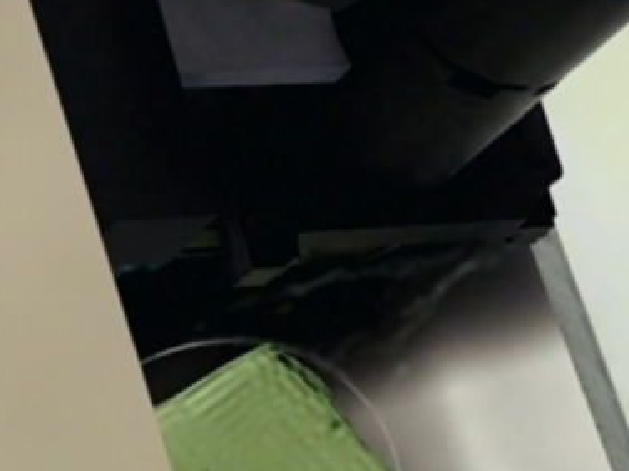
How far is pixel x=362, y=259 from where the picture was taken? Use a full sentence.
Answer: From the viewpoint of this photo, pixel x=362, y=259 is 108.8 cm away.
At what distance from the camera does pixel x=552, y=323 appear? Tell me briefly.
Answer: Pixel x=552, y=323 is at a depth of 110.1 cm.
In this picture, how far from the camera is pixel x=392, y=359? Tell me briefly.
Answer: The camera depth at pixel x=392, y=359 is 109.8 cm.
